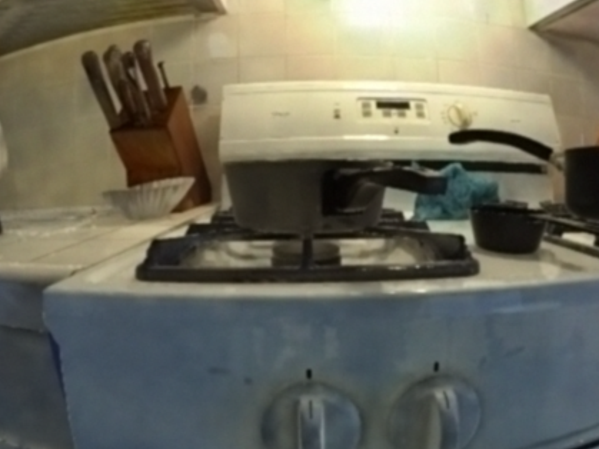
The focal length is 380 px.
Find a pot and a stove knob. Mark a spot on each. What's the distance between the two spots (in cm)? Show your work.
Pot: pixel (343, 198), depth ~ 28.0 cm
Stove knob: pixel (299, 413), depth ~ 18.3 cm
Offset in the image plane ~ 12.3 cm
Depth offset = 28.0 - 18.3 = 9.7 cm
Distance = sqrt(offset in the image plane**2 + depth offset**2) = sqrt(12.3**2 + 9.7**2) = 15.7 cm
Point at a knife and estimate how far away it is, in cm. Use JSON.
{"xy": [147, 62], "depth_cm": 50.9}
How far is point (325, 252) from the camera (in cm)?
34.5
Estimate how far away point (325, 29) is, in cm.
80.1
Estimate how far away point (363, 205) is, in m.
0.281
